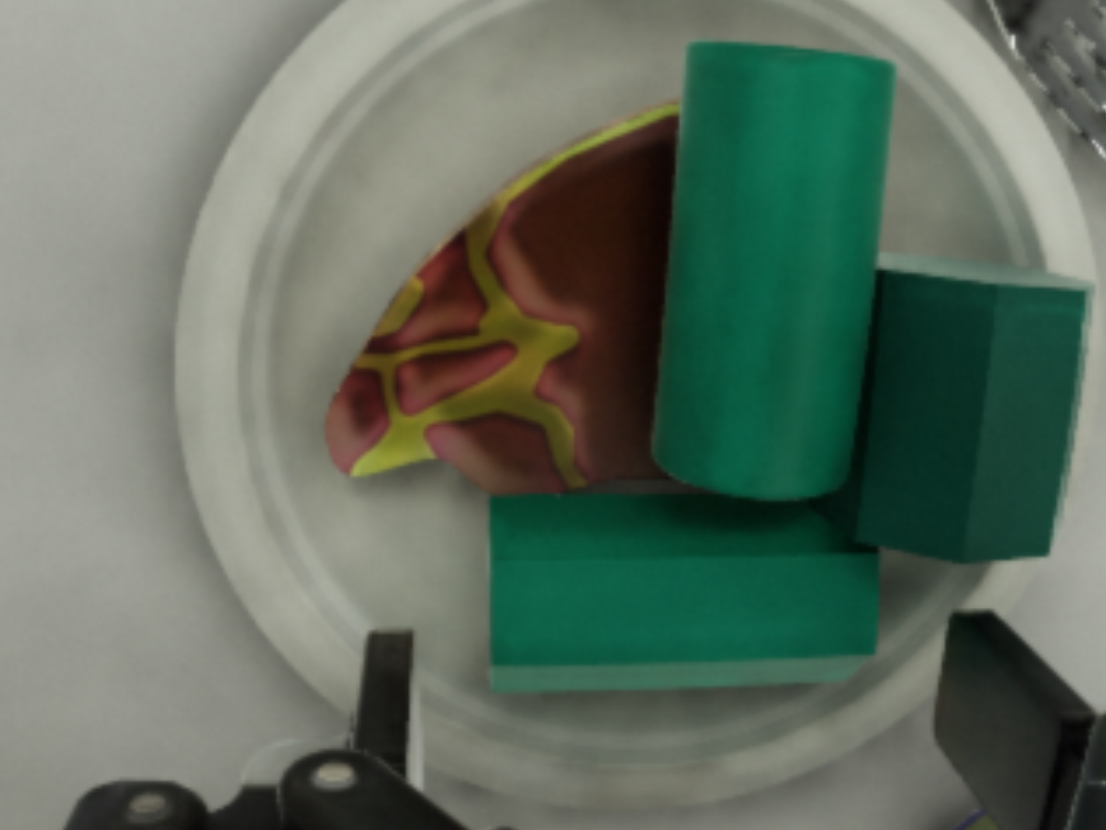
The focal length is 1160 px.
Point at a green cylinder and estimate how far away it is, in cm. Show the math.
Position in the image: (754, 166)
Edge pixels: (754, 496), (791, 45)
Size in pixels = sqrt((791 - 754)^2 + (496 - 45)^2) = 453 px
Actual size: about 6.0 cm
Depth = focal length * actual size / size in pixels = 1160 * 6.0 / 453 = 15.4 cm
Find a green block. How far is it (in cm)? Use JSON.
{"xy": [1013, 397], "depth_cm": 15.2}
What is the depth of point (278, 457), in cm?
18.3
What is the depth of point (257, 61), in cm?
17.8
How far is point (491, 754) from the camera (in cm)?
19.3
